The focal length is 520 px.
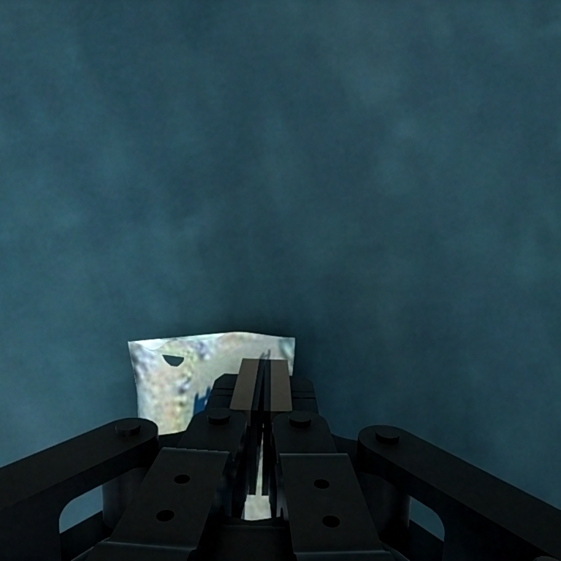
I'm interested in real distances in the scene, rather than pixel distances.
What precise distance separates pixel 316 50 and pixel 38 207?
10.9cm

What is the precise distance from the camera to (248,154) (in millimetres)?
179

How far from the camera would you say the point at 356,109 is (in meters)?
0.18

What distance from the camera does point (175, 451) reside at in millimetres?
91

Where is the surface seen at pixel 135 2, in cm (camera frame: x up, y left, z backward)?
(9.4, 4.9, -17.6)

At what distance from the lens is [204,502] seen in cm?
7.8

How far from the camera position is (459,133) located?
0.590 ft

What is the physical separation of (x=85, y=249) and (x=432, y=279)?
0.394ft

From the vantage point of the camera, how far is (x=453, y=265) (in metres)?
0.18

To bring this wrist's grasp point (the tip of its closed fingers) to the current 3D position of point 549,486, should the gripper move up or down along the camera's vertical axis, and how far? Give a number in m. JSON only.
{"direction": "down", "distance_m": 0.039}

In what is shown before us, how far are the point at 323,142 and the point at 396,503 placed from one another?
119mm

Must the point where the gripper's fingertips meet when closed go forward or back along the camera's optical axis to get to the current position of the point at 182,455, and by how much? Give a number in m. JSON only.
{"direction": "back", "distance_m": 0.062}

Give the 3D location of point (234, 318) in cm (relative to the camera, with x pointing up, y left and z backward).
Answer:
(-1.3, 1.6, -18.1)

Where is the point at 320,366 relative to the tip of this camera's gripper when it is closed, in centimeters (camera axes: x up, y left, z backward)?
(0.5, -1.9, -3.0)

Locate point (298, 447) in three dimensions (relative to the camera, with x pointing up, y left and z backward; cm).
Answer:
(-3.3, -0.4, -10.3)

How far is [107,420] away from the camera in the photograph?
0.596ft

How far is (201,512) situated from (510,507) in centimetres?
5.1

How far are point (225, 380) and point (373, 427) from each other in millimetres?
50

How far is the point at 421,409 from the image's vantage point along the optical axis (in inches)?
7.22

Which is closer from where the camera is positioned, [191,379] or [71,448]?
[71,448]

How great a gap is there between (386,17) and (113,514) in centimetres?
17.0

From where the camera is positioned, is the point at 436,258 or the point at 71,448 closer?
the point at 71,448

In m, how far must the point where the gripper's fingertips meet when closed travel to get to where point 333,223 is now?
0.07

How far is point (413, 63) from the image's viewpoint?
179 millimetres
